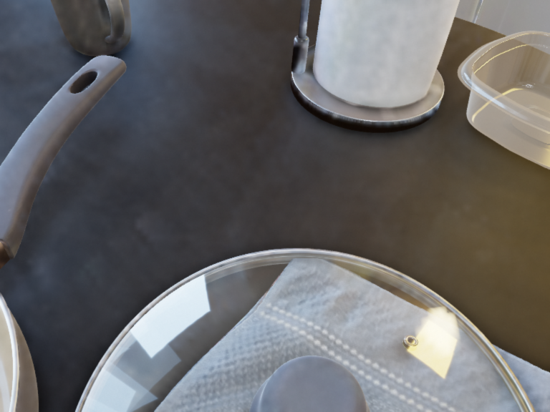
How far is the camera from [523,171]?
453 mm

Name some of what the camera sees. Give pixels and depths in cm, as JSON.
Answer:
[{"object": "paper towel holder", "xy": [364, 116], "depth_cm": 47.9}, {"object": "cookware", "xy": [25, 161], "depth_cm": 32.9}]

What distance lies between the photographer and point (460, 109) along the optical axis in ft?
1.709

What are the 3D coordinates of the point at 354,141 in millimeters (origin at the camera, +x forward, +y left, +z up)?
(477, -79, 64)

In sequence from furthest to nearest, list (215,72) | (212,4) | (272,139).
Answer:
(212,4) > (215,72) > (272,139)

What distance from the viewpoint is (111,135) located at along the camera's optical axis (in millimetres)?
473

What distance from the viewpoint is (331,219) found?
1.324 feet

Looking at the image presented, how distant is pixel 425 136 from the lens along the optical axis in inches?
19.11

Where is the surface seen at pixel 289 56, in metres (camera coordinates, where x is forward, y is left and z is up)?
(0.589, -0.018, 0.182)

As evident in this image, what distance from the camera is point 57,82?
0.535 meters

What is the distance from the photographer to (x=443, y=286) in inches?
14.18

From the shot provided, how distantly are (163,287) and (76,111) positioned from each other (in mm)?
142

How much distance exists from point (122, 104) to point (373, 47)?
0.857 feet

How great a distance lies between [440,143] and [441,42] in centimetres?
9.5

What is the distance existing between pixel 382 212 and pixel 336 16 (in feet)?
0.618

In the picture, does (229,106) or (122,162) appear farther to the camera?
(229,106)

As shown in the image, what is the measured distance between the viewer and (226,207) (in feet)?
1.347

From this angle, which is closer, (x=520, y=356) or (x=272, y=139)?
(x=520, y=356)
